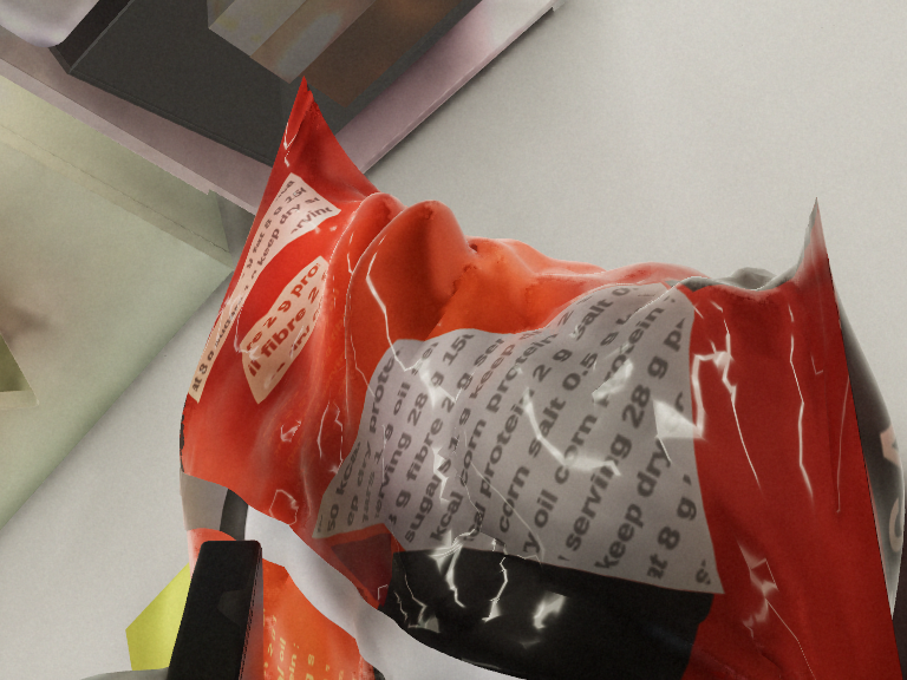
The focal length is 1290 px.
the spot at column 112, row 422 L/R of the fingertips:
left
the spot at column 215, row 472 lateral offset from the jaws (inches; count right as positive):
-2.0
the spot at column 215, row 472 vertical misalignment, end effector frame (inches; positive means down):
0.4
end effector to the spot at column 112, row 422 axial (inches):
8.8
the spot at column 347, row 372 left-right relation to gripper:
left
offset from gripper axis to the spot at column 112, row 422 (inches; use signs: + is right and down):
[-3.8, 2.3]
